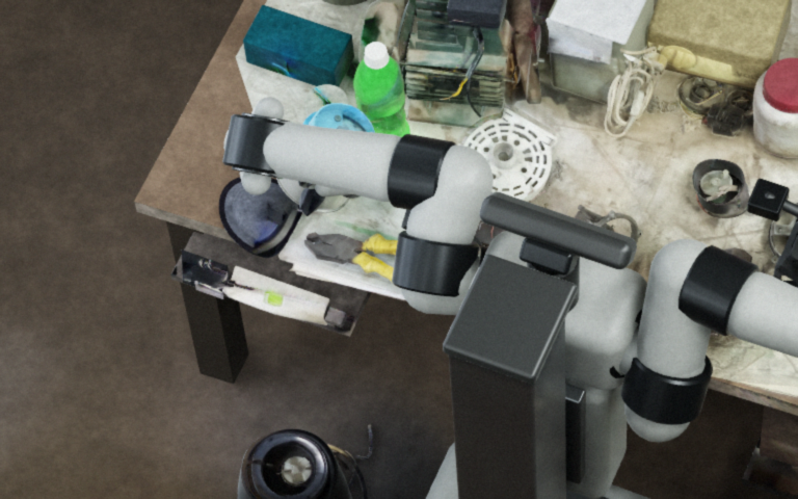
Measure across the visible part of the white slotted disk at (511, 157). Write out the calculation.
Real size ~ 12.4 cm
Endpoints: (471, 134), (547, 178)
Apparent size = sqrt((547 - 471)**2 + (178 - 134)**2) = 88 px
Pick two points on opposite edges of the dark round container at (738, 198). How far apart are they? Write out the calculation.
Real size ~ 8.3 cm
Endpoints: (714, 159), (728, 218)
Apparent size = sqrt((728 - 714)**2 + (218 - 159)**2) = 61 px
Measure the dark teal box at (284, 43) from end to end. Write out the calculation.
Real size ~ 14.9 cm
Endpoints: (248, 31), (349, 66)
Apparent size = sqrt((349 - 248)**2 + (66 - 31)**2) = 107 px
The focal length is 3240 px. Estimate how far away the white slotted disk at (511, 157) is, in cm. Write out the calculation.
Distance from the camera = focal length * real size / apparent size = 3240 * 12.4 / 88 = 456.5 cm
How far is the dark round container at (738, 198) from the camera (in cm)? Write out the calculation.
Distance from the camera = focal length * real size / apparent size = 3240 * 8.3 / 61 = 440.9 cm
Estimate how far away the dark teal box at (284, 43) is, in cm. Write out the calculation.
Distance from the camera = focal length * real size / apparent size = 3240 * 14.9 / 107 = 451.2 cm
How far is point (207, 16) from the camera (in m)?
5.24
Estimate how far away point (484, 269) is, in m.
3.57
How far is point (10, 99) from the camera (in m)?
5.17
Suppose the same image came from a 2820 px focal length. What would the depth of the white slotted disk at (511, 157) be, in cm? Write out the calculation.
Distance from the camera = focal length * real size / apparent size = 2820 * 12.4 / 88 = 397.4 cm
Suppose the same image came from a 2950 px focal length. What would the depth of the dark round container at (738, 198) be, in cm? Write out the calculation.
Distance from the camera = focal length * real size / apparent size = 2950 * 8.3 / 61 = 401.4 cm
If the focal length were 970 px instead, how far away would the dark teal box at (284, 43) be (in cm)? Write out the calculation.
Distance from the camera = focal length * real size / apparent size = 970 * 14.9 / 107 = 135.1 cm
